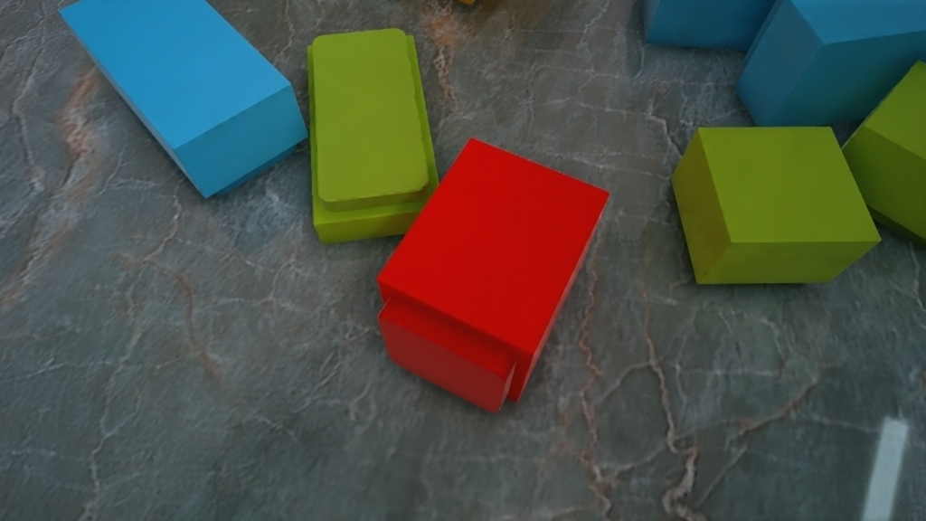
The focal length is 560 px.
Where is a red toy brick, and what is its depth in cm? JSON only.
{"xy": [458, 289], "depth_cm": 10.1}
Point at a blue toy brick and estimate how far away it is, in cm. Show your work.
Location: (186, 52)
Opposite edges: (136, 113), (236, 31)
Span in pixels = √((236 - 136)² + (113 - 31)²) = 129 px
Physical span ≈ 3.3 cm
Depth = focal length × physical span / span in pixels = 560 × 3.3 / 129 = 14.3 cm
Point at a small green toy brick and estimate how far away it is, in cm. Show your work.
Location: (816, 219)
Opposite edges: (774, 126), (776, 283)
Span in pixels = √((776 - 774)² + (283 - 126)²) = 157 px
Physical span ≈ 3.6 cm
Depth = focal length × physical span / span in pixels = 560 × 3.6 / 157 = 12.8 cm
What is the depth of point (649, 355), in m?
0.13
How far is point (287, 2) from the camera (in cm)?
18.8
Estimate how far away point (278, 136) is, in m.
0.14
